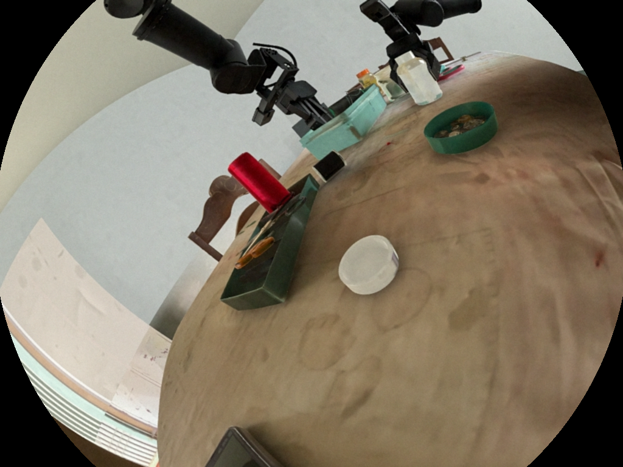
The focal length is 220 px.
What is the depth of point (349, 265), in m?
0.16
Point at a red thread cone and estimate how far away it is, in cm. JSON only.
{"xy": [250, 174], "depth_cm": 30.0}
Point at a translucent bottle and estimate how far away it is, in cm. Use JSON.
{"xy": [425, 86], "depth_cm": 27.7}
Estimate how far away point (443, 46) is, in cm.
58.9
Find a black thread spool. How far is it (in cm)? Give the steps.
Location: (337, 162)
Opposite edges: (318, 175), (341, 156)
Size in pixels = √((341 − 318)² + (175 − 156)²) = 30 px
True size ≈ 4.7 cm
Distance = focal length × true size / size in pixels = 220 × 4.7 / 30 = 34.5 cm
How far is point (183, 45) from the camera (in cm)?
22.1
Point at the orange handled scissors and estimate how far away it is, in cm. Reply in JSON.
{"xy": [248, 256], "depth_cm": 22.2}
